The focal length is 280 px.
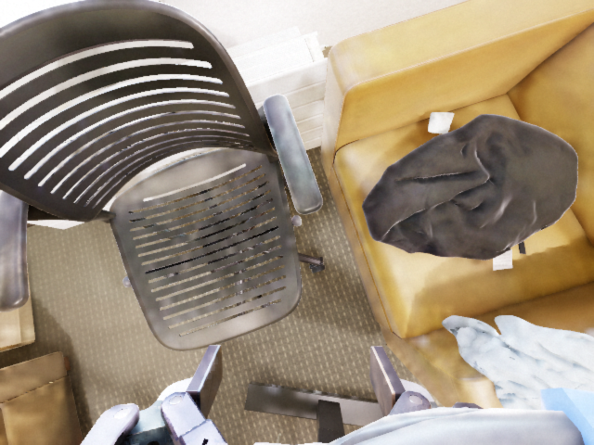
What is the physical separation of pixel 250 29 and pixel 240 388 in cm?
121.3

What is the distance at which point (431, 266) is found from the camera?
0.711 meters

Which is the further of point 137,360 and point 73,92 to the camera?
point 137,360

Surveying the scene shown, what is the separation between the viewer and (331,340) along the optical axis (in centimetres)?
110.7

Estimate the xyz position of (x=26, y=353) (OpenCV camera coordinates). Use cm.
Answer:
(-114.6, 55.7, 116.6)

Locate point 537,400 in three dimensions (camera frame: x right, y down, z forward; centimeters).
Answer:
(34.4, 25.4, 39.4)

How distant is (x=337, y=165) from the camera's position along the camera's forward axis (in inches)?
33.54

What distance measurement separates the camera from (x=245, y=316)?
2.281 feet

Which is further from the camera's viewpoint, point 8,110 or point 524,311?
point 524,311

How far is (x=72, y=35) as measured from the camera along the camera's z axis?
0.390m

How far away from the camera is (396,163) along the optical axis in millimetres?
645

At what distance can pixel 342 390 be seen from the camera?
42.30 inches

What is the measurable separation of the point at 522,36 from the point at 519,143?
8.38 inches

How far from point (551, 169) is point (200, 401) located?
81.8cm

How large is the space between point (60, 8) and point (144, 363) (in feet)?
3.935

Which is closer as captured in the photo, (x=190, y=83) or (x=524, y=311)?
(x=190, y=83)

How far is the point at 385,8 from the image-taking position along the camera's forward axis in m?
0.724
